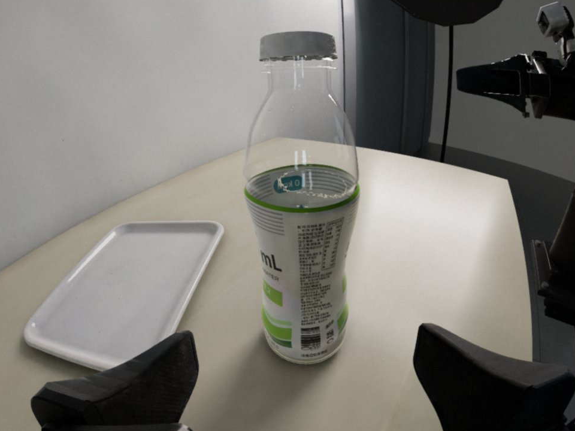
The bottle cap at column 296, row 46 has a depth from the camera of 123 millimeters.
The distance of the bottle cap at column 296, row 46 from the white tray at column 151, row 265 is about 311 millimeters.
Seen from the camera, the white tray at column 151, row 265 lies at a depth of 337 millimeters.
Of the pair the spot at pixel column 484, row 233 and the clear bottle at column 293, row 171, the one farther out is the spot at pixel column 484, row 233.
The vector from the spot at pixel column 254, row 261 to the clear bottle at column 293, row 171 has a length of 221 millimeters.
The camera sees the spot at pixel column 70, row 20 at a depth of 345 millimeters.
The Euclidean distance from the spot at pixel column 19, row 322 to the spot at pixel column 53, row 85 measures 390 millimeters.
Between the spot at pixel column 471, row 357 and the spot at pixel column 19, row 322, the one that comes first in depth is the spot at pixel column 471, row 357.
